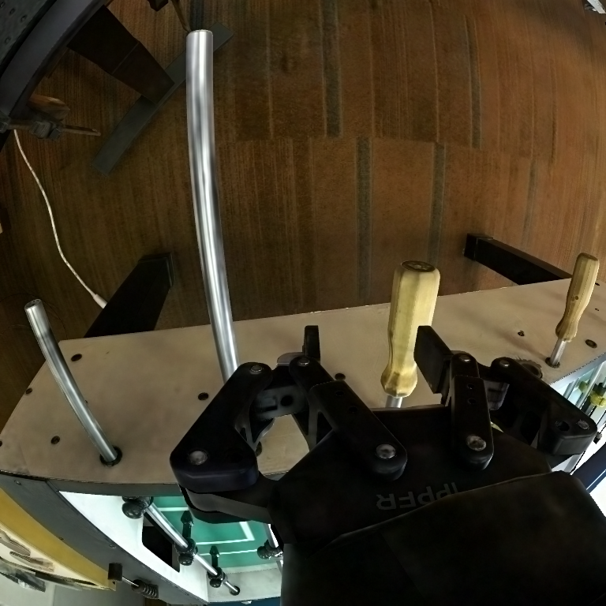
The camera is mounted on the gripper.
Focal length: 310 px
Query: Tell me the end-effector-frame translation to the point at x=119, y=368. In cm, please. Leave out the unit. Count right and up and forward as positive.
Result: (-30.5, -14.1, 16.7)
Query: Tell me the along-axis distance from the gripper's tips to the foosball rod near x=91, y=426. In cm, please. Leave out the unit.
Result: 1.0
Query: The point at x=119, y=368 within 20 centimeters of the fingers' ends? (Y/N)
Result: N.
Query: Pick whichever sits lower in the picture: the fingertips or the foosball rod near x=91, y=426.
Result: The foosball rod near x=91, y=426.
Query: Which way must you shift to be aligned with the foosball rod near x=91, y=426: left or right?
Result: left
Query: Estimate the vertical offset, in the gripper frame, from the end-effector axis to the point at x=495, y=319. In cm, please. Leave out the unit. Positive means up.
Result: -11.5
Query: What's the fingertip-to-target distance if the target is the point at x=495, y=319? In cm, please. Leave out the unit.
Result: 44.2
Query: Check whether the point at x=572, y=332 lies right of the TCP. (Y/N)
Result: Y.
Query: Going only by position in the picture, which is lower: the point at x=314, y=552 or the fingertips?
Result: The point at x=314, y=552.
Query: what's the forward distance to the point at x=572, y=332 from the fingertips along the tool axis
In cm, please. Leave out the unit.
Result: 13.7
